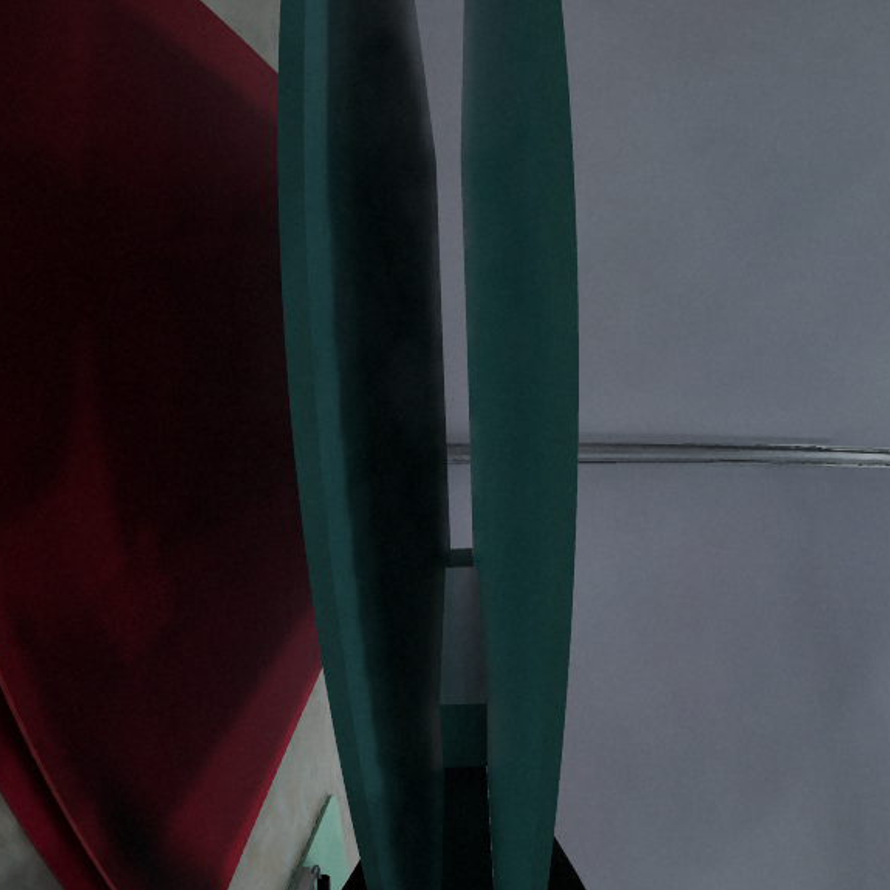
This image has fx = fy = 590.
Question: Point the gripper at point [2, 318]: going by the camera picture, up or down?
Answer: up

Question: left shift needed to align gripper with point [571, 3]? (yes/no)
Answer: no

Question: What is point [225, 39]'s position relative to the fingertips, in the tool frame?
Answer: left: 6.7 centimeters / up: 16.4 centimeters / forward: 10.5 centimeters

